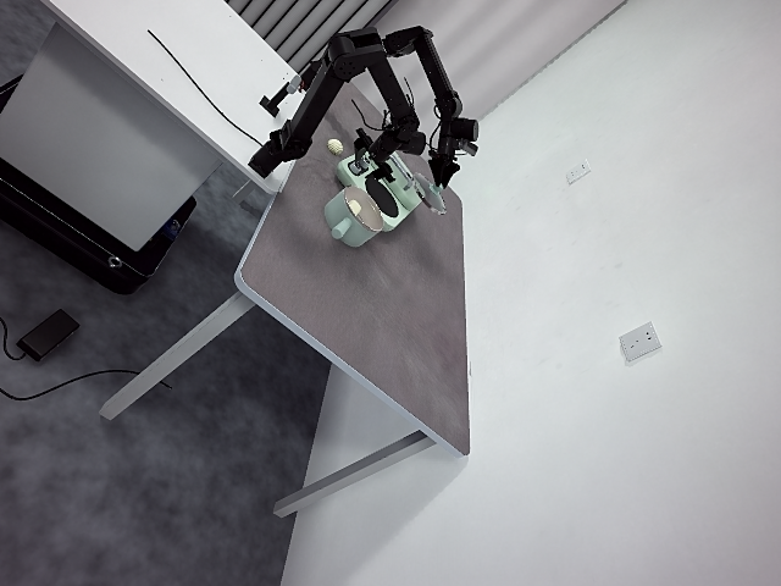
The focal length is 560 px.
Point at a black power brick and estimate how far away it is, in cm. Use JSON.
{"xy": [40, 348], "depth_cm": 152.3}
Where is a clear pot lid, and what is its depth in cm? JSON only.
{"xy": [438, 205], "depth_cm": 172.2}
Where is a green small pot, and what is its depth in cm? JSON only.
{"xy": [338, 221], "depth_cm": 153.1}
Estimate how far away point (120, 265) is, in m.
1.718
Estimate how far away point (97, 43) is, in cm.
122.0
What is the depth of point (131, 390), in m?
1.505
